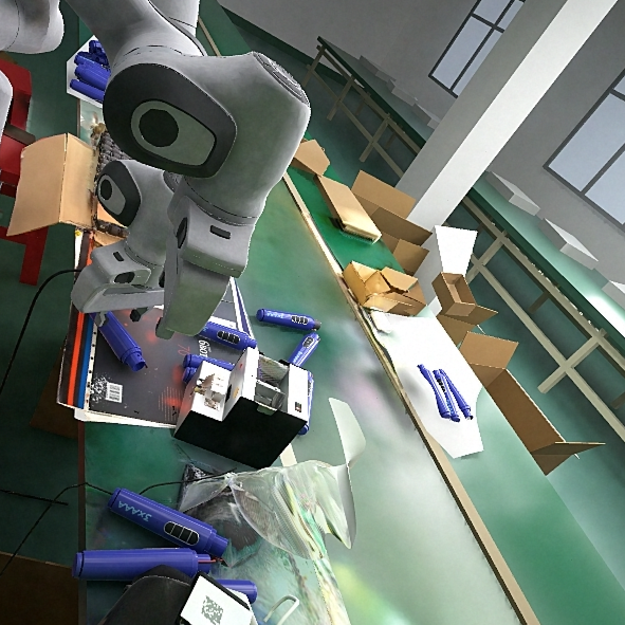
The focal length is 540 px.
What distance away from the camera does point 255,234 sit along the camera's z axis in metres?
1.669

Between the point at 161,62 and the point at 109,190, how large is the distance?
1.424 ft

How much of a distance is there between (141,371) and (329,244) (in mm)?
1059

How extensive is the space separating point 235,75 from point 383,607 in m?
0.820

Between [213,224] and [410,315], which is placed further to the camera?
[410,315]

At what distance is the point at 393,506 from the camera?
3.521ft

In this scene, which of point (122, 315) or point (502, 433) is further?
point (502, 433)

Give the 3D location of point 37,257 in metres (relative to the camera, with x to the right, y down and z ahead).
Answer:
(-1.013, -0.203, 1.968)

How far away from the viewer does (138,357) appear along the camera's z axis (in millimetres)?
935

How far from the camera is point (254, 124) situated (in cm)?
47.5

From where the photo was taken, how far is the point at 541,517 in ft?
4.285

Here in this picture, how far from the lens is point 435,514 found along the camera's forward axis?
1.121 meters

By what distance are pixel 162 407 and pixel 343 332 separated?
0.673 meters

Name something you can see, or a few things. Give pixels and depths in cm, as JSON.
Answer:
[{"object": "blue casing", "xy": [116, 335], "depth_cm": 94.8}, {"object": "silver black machine", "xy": [243, 414], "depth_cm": 85.7}, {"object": "clear plastic bag", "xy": [317, 503], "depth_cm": 75.1}]

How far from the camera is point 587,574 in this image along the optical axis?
1229mm

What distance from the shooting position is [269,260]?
1584mm

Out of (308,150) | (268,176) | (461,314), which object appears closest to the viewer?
(268,176)

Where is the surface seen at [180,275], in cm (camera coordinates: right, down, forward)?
(-12.4, -3.5, 50.3)
